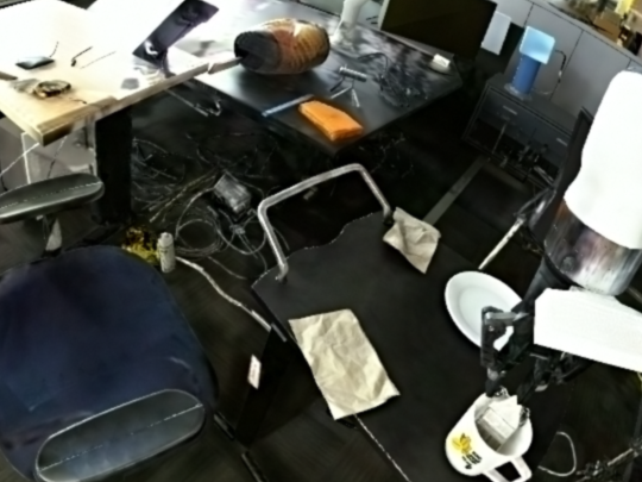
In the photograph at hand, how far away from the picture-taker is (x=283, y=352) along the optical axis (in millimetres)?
822

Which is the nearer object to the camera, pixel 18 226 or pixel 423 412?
pixel 423 412

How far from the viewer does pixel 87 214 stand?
5.421 feet

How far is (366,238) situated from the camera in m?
0.859

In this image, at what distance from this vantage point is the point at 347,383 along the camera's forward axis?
61.0 cm

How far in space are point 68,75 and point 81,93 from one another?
0.112 meters

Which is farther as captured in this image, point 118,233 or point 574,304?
point 118,233

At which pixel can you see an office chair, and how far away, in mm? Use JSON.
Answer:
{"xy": [134, 365], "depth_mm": 783}

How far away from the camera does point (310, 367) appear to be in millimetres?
612

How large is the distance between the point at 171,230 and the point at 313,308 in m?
1.176

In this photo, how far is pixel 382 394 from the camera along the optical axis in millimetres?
609

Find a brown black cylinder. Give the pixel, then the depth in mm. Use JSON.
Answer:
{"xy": [302, 45], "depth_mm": 1673}

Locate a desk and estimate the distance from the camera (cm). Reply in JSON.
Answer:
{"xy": [108, 43], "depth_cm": 114.2}

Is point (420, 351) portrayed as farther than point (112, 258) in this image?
No

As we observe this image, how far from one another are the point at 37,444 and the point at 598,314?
788mm

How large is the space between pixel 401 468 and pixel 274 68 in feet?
4.974

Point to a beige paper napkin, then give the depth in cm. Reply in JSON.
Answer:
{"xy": [352, 375], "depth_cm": 62.2}

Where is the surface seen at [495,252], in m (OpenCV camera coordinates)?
(0.708, 0.045, 1.804)

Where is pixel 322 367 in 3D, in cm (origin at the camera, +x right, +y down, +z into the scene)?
(0.4, 17.2, 62.0)

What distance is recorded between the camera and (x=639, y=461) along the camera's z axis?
54.9 cm

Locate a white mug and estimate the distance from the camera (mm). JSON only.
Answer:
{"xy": [465, 444], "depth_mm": 525}

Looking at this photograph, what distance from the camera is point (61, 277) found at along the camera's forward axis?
2.852 ft
